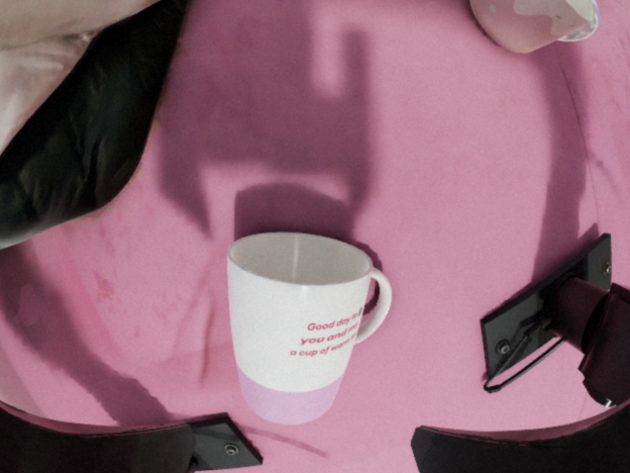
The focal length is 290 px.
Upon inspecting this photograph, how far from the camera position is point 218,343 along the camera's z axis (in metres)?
0.218

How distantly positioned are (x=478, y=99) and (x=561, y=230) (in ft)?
0.548

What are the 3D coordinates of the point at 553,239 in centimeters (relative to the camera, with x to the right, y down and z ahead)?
(24.5, 0.3, 22.3)

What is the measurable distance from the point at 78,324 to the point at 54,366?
0.112 metres

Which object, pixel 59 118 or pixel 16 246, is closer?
pixel 59 118

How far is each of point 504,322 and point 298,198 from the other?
0.214m

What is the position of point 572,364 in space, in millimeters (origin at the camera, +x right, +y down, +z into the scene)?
(351, 174, 250)

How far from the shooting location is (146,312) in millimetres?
213

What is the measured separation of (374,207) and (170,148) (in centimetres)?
15.7

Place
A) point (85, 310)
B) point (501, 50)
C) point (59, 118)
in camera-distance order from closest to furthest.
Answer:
point (59, 118) < point (501, 50) < point (85, 310)

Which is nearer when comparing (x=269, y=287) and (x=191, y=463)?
(x=269, y=287)

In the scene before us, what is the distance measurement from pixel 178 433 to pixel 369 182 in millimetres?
183

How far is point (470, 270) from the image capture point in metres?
0.214

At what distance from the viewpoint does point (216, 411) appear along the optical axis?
0.235m

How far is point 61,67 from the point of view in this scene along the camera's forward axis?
98 millimetres

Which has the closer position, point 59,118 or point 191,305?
point 59,118

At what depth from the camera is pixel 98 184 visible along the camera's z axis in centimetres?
17.3

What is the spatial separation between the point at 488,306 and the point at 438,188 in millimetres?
120

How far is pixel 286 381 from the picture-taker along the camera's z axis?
13.8 cm

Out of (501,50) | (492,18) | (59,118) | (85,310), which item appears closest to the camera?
(59,118)

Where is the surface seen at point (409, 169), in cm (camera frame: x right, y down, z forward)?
(6.9, -4.9, 19.8)

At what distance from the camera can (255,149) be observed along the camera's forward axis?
19.1cm

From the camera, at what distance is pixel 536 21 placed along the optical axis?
12.8 cm
